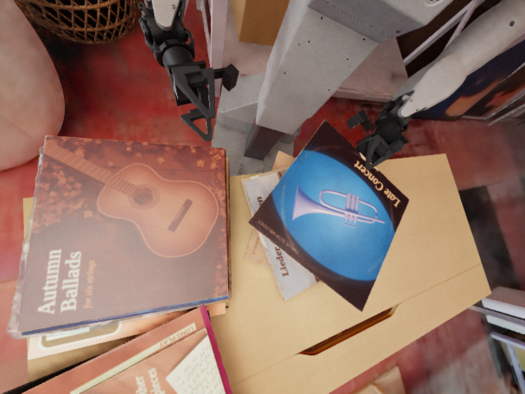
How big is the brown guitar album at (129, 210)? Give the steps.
True size ≈ 31.7 cm
Endpoints: (122, 314), (134, 141)
Size in pixels = √((134 - 122)² + (314 - 141)²) = 173 px
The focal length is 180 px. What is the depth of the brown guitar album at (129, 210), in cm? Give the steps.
Distance from the camera = focal length · true size / size in pixels = 180 · 31.7 / 173 = 33.0 cm
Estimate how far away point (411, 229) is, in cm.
61.6
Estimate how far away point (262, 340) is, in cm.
41.2
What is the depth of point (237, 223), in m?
0.44
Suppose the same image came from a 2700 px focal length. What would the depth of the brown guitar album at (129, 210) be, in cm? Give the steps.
Distance from the camera = focal length · true size / size in pixels = 2700 · 31.7 / 173 = 494.7 cm
